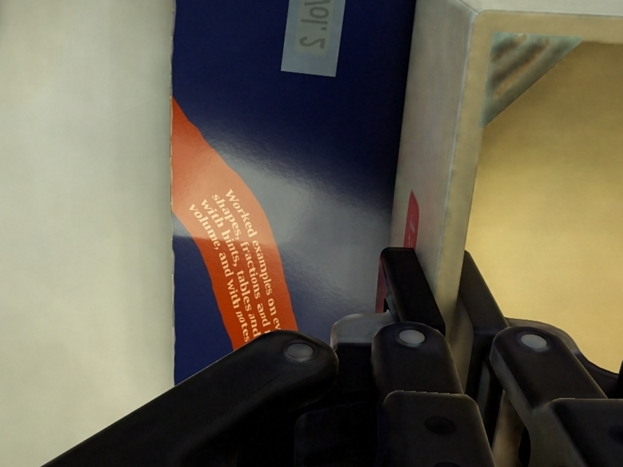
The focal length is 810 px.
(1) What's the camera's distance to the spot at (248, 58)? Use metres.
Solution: 0.194
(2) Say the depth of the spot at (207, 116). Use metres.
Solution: 0.199
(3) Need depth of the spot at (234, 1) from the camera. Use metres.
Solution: 0.189
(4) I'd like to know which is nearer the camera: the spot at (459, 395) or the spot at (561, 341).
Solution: spot at (459, 395)
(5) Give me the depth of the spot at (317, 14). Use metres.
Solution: 0.190
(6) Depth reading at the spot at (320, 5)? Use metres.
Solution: 0.190
